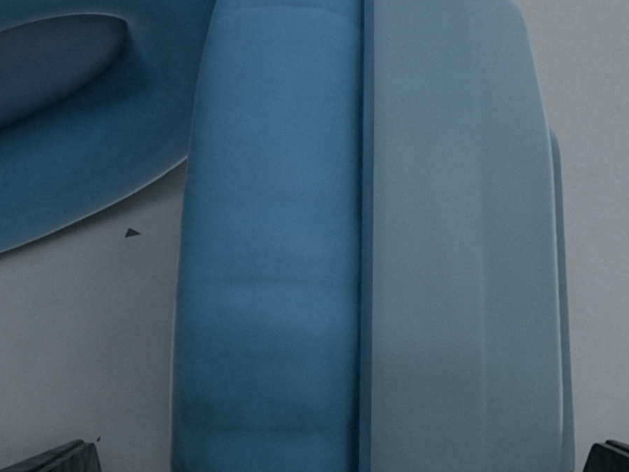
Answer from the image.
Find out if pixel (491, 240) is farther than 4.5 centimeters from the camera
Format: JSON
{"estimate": true}
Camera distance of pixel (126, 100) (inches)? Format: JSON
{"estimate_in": 6.1}
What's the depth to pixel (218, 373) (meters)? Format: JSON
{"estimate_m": 0.078}
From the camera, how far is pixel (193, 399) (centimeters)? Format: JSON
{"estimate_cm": 7.9}
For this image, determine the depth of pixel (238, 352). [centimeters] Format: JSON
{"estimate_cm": 7.8}
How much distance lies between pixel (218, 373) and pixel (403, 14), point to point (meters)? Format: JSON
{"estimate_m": 0.047}
